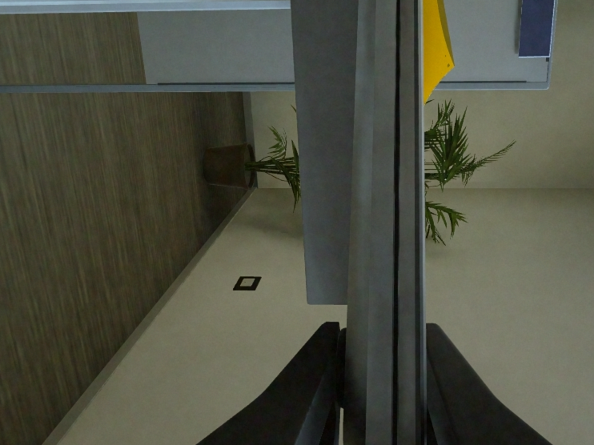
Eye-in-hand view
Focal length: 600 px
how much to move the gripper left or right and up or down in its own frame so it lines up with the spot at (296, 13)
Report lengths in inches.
1.1 in to the left, 1.6 in up
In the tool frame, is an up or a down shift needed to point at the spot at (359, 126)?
Up
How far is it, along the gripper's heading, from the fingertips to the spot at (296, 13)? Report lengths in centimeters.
11.5 cm
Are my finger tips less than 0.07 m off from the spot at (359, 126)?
Yes
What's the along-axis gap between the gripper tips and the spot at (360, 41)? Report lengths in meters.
0.023 m
